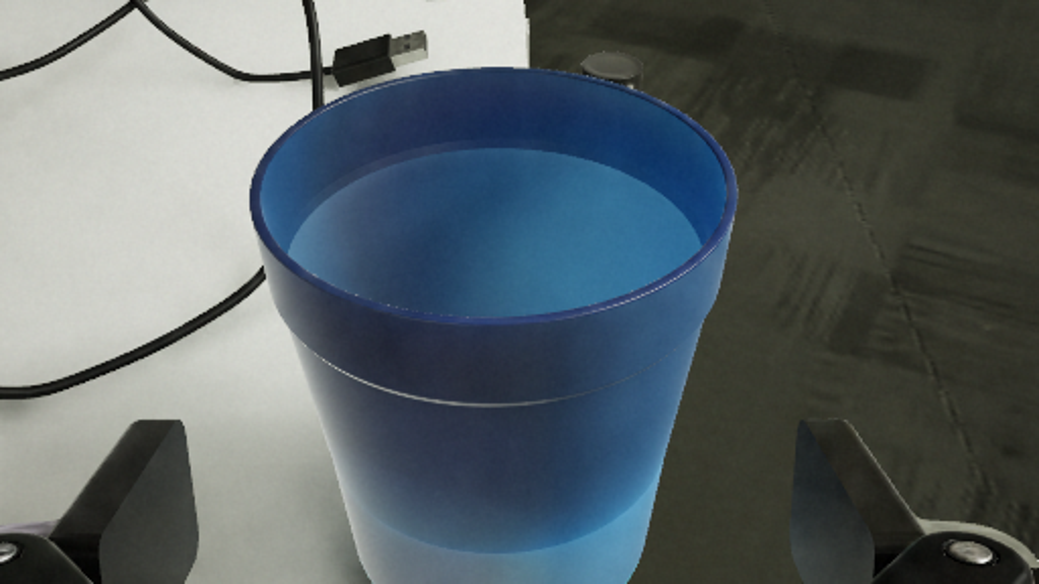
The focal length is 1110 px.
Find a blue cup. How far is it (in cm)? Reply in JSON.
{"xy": [453, 382], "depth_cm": 15.2}
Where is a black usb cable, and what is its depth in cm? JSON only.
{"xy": [348, 71], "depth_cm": 37.0}
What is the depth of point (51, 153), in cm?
34.3
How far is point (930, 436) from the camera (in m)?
1.10
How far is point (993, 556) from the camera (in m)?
0.11
